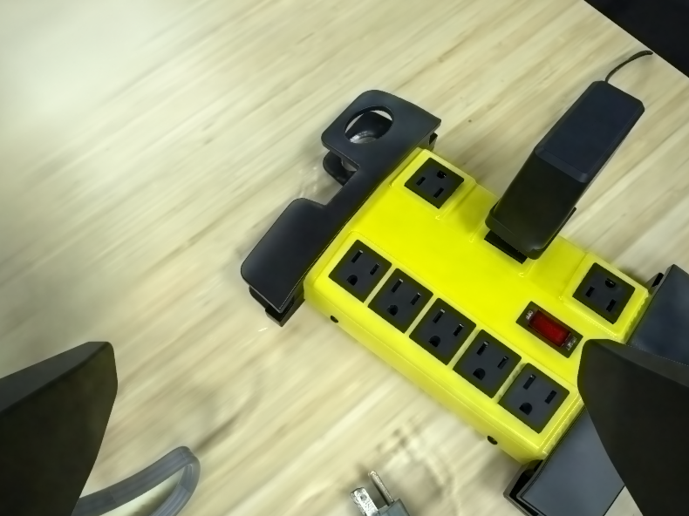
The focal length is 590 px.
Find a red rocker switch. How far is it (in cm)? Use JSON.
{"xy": [549, 332], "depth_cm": 31.8}
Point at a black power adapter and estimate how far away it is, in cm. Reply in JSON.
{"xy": [557, 182], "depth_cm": 28.1}
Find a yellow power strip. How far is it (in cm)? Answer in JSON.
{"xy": [462, 280], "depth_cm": 33.2}
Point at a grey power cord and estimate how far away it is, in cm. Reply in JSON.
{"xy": [180, 495], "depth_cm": 32.1}
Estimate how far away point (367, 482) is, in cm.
33.9
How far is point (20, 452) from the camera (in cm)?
7.9
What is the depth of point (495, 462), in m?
0.34
